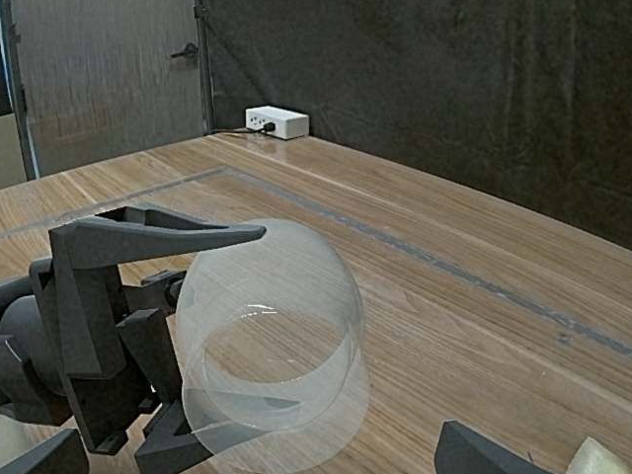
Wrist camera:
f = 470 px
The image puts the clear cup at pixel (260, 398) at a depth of 5.2in.
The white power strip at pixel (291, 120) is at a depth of 38.3in.
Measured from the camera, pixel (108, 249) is 6.8in away.
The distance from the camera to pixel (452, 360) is 15.8in.
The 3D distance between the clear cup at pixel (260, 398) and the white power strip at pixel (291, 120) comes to 35.1in.
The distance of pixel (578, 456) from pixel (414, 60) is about 26.0in.
